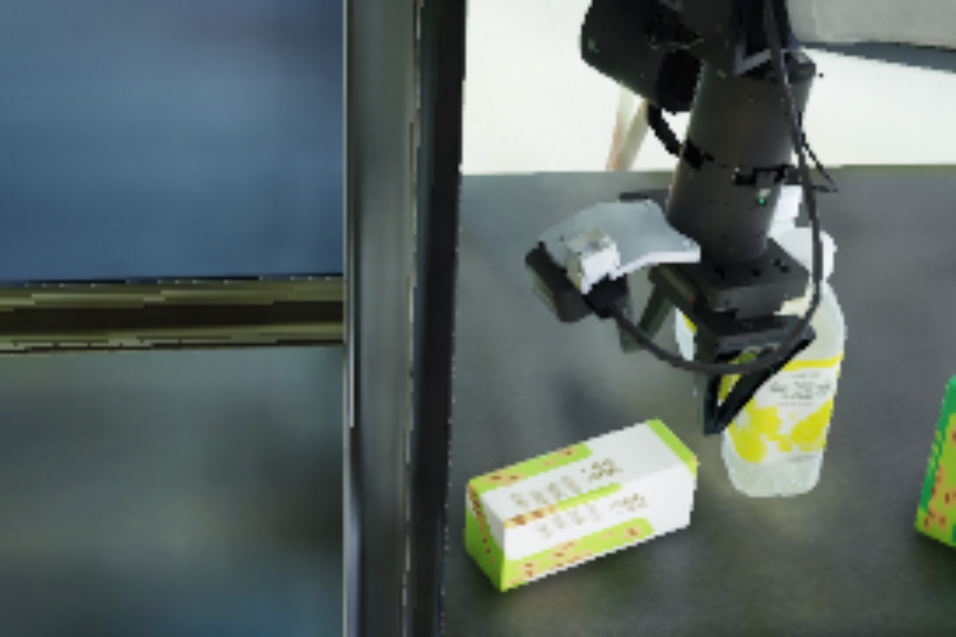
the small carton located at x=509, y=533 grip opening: 6.6 cm.
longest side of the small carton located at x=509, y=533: 13.9 cm.
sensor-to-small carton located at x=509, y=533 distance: 119.9 cm.
